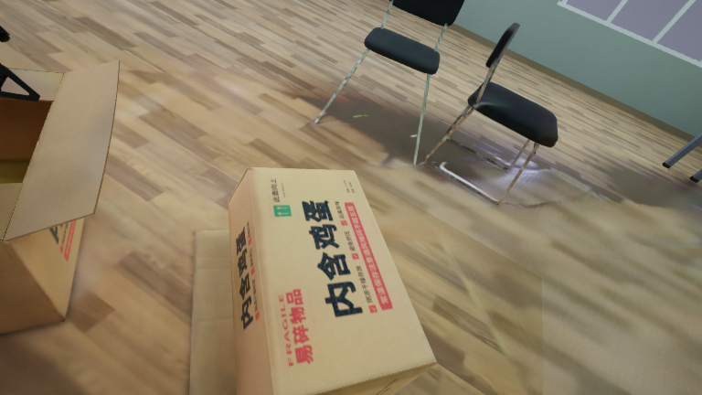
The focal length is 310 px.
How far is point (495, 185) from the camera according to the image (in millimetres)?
1868

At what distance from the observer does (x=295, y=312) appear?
0.656 m

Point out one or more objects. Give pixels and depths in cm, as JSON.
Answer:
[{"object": "chair", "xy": [440, 14], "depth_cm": 173.4}, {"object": "brown cardboard box", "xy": [267, 311], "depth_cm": 64.1}]

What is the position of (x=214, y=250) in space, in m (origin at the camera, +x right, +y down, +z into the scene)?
(-0.442, 0.170, 1.016)

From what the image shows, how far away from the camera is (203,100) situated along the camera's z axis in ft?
5.232

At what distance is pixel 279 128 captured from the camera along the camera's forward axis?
1.618 m

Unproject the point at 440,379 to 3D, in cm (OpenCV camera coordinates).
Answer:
(27.2, 55.6, 95.8)

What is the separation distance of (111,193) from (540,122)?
1833 mm

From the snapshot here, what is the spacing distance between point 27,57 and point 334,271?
5.825 feet

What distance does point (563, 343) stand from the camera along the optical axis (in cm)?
119.5

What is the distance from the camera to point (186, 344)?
2.707ft

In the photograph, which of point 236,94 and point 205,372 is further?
point 236,94

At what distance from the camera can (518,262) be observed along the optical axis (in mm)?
1442

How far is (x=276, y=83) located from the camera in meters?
1.937

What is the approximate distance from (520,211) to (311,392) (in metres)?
1.584

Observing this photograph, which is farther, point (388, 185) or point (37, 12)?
point (37, 12)

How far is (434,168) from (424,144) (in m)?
0.239

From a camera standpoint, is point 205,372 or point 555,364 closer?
point 205,372
